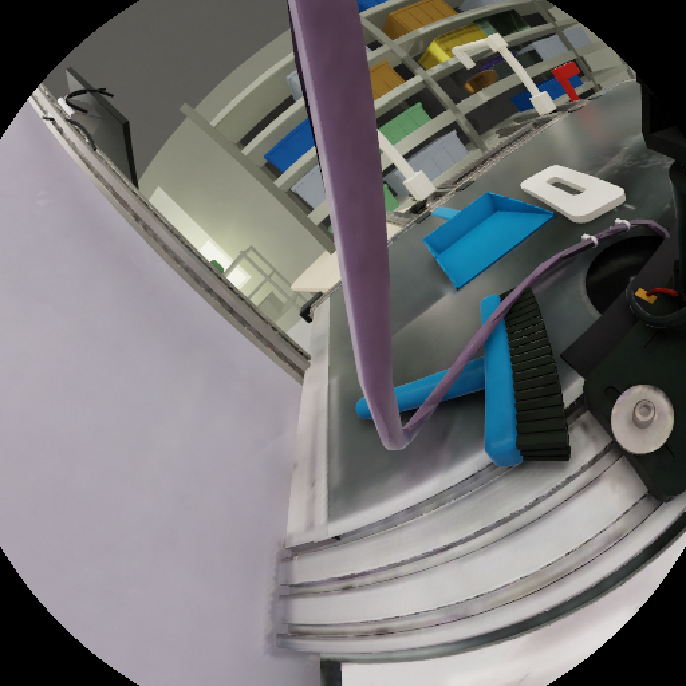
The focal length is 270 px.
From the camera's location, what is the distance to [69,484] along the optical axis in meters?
0.077

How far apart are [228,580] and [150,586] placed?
51 millimetres

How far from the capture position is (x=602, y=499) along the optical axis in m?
0.060

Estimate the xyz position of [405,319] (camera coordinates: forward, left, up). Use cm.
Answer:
(26.5, -6.1, 2.3)

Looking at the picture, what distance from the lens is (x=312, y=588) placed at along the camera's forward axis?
5.00 inches

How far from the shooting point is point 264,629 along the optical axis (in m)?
0.099

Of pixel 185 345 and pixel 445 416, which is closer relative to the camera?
pixel 445 416

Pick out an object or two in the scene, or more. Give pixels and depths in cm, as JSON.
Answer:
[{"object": "blue dustpan", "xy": [461, 252], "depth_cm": 26.9}, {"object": "blue brush", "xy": [529, 398], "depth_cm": 9.6}, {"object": "white slotted plate", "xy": [600, 194], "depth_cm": 13.9}]

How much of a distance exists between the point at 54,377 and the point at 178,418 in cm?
9.8

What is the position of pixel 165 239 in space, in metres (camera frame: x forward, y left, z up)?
(0.262, 0.210, 0.123)

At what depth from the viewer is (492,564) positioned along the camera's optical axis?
76 millimetres

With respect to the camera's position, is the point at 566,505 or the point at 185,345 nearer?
the point at 566,505

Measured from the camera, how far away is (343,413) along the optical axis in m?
0.230

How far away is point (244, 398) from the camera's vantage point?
9.78 inches

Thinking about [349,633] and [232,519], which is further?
[232,519]

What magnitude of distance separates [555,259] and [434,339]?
0.112m

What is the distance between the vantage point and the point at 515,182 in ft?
0.964

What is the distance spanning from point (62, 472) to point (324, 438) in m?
0.196
